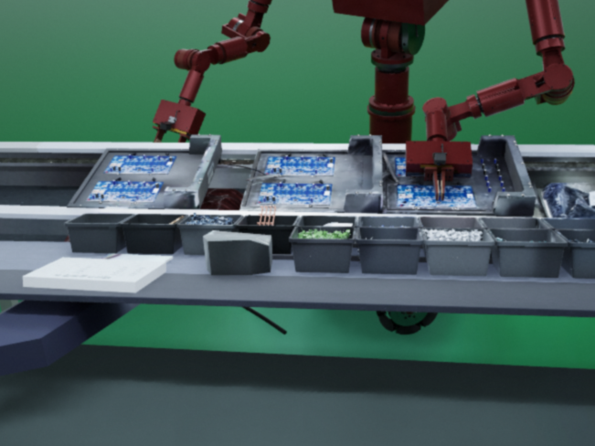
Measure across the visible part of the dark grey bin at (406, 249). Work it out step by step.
Real size: about 10.6 cm
Opposite edges: (359, 250), (420, 251)
Size in the image = sqrt((420 - 359)^2 + (251 - 250)^2) = 61 px
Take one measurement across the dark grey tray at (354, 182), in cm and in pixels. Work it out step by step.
Real size: about 31.6 cm
Opposite edges: (250, 174), (382, 174)
Size in the image = 382 - 250 = 132 px
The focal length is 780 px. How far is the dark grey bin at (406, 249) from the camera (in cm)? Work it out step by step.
Depth = focal length * real size / size in the image = 780 * 10.6 / 61 = 135.5 cm
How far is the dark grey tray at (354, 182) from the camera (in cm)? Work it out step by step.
Depth = focal length * real size / size in the image = 780 * 31.6 / 132 = 186.7 cm
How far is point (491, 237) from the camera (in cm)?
137.3
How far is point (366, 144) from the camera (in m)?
1.88
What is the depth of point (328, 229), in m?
1.50
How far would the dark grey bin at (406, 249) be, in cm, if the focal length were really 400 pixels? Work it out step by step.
Depth = focal length * real size / size in the image = 400 * 10.6 / 61 = 69.5 cm
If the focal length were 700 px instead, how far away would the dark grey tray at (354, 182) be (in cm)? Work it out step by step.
Depth = focal length * real size / size in the image = 700 * 31.6 / 132 = 167.6 cm
